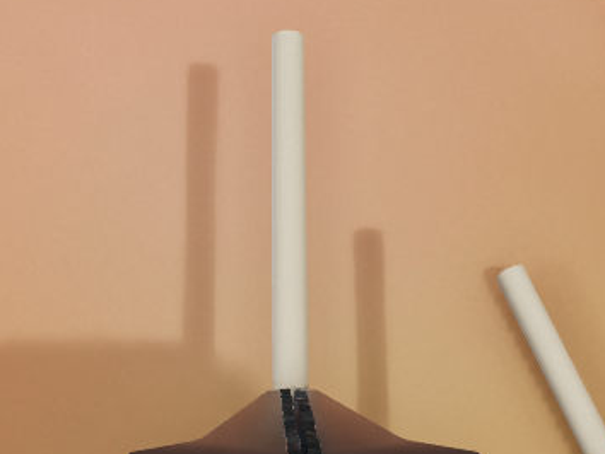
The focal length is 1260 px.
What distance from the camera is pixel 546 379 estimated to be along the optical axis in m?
0.157

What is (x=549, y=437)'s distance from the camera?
6.10 inches

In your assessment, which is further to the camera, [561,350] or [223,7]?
[223,7]

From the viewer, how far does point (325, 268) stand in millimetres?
166

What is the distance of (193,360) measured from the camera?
16.5 centimetres

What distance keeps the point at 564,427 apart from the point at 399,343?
0.023 meters

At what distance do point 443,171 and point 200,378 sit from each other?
0.042 metres

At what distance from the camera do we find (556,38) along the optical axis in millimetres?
173

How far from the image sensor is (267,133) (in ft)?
0.572

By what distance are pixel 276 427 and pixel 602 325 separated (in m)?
0.067

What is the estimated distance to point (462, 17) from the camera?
0.176m

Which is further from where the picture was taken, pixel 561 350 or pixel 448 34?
pixel 448 34

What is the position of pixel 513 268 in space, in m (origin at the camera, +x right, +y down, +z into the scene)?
(0.026, 0.005, 0.158)

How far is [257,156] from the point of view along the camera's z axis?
173 millimetres

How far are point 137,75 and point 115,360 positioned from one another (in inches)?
1.65

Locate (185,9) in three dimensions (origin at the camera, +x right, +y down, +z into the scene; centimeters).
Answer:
(-1.7, -3.1, 18.3)
